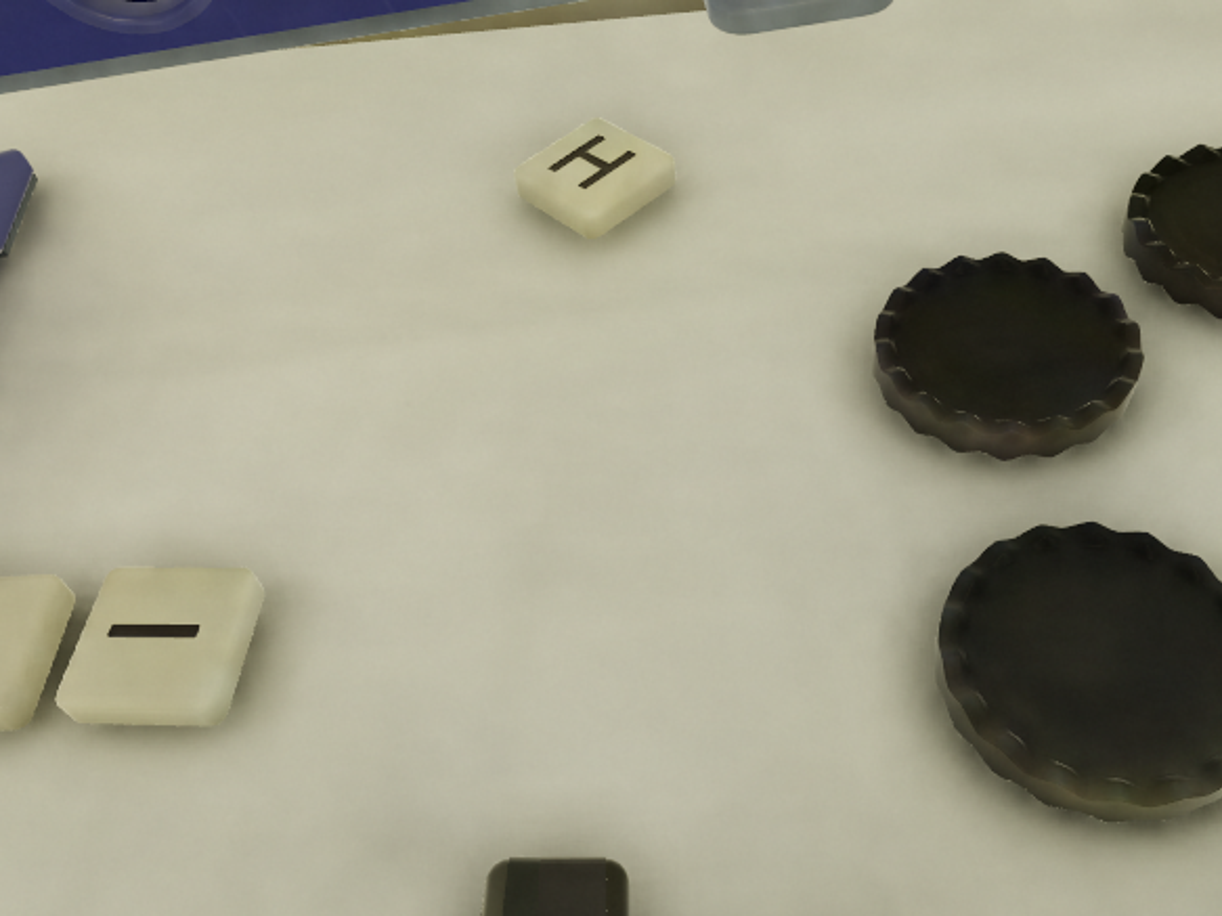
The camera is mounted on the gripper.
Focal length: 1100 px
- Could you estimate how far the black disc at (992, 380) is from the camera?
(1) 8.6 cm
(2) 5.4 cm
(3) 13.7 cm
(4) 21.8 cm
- 3
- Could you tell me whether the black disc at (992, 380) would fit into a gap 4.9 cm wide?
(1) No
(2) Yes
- 2
